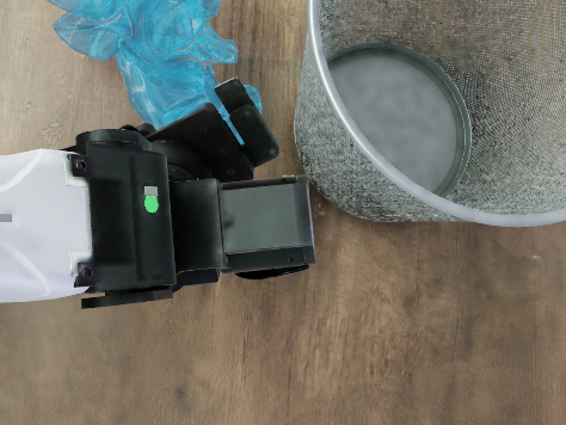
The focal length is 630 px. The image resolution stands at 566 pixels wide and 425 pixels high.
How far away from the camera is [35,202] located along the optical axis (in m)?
0.266

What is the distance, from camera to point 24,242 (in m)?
0.260

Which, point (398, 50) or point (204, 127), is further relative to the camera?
point (398, 50)

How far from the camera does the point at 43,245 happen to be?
26.6cm

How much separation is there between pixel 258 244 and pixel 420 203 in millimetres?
98

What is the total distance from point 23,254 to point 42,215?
0.018 metres

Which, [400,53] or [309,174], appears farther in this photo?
[400,53]

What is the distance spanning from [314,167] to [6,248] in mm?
314

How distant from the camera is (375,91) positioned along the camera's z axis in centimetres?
62.1

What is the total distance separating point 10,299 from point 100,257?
0.133 feet

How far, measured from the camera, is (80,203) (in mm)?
283

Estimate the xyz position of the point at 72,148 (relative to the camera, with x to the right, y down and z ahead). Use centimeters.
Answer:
(-9.4, -2.9, 29.5)

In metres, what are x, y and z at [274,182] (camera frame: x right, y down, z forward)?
(-0.005, -0.019, 0.387)

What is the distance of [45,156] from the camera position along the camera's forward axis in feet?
0.901

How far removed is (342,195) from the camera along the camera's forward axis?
0.523 meters

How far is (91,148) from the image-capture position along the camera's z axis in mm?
291

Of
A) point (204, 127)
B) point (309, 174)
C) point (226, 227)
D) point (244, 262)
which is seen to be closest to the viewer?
point (226, 227)

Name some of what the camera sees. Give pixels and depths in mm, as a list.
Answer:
- grey mesh trash bin (371, 98): 619 mm
